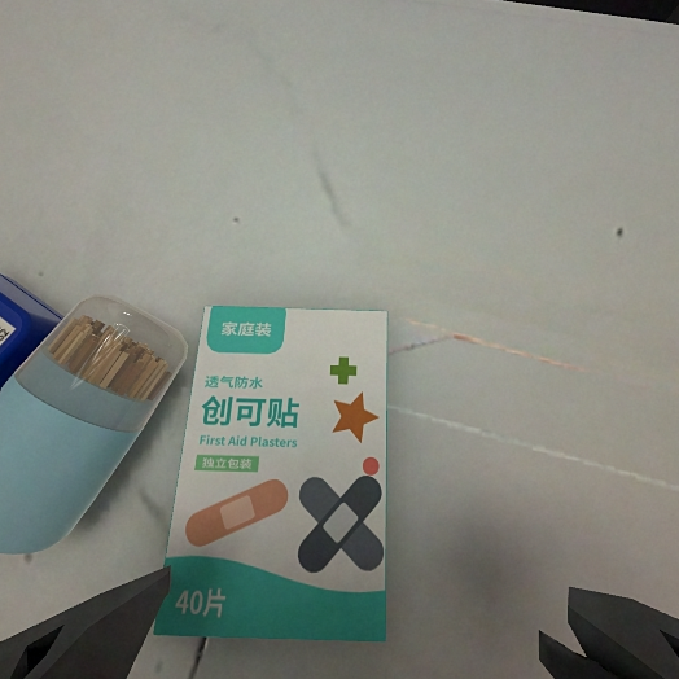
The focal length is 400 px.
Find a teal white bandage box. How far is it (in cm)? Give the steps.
Location: (284, 495)
Opposite edges: (178, 470), (387, 476)
Size in the image = √((387 - 178)² + (476 - 470)²) = 209 px
Actual size ≈ 6.6 cm
Depth = focal length × actual size / size in the image = 400 × 6.6 / 209 = 12.6 cm
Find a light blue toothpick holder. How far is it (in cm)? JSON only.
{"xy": [9, 456], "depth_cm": 11.5}
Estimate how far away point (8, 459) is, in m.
0.115
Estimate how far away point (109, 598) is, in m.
0.070
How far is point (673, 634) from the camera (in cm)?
6.1
